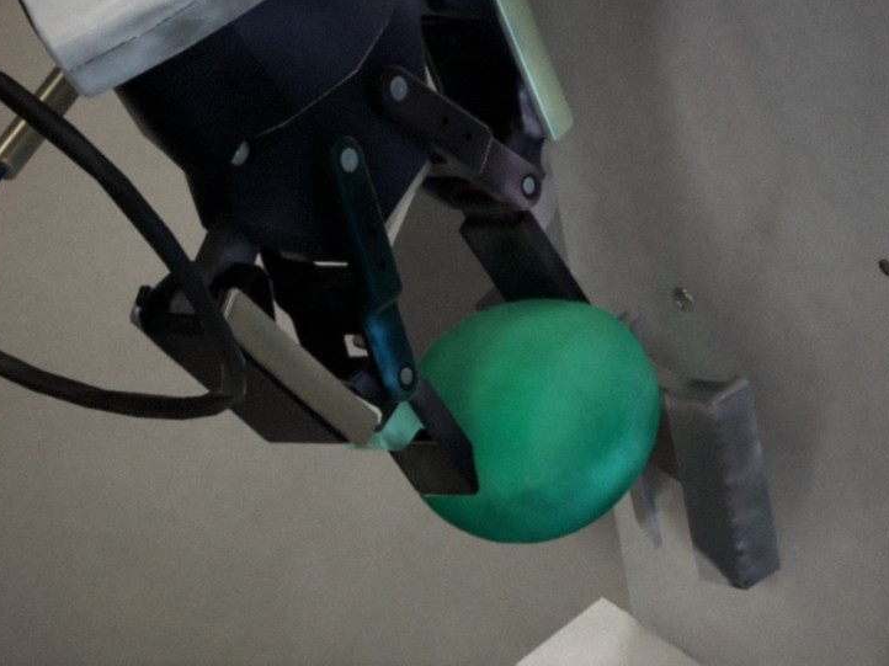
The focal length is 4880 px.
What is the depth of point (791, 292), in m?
1.290
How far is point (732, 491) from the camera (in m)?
1.349
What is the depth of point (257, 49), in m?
1.133
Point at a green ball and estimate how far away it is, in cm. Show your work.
Position in the image: (581, 441)
Opposite edges: (534, 543), (541, 298)
Size in pixels = sqrt((541 - 534)^2 + (543 - 298)^2) = 245 px
True size: about 6.3 cm
Depth = focal length * true size / size in pixels = 4880 * 6.3 / 245 = 125.5 cm
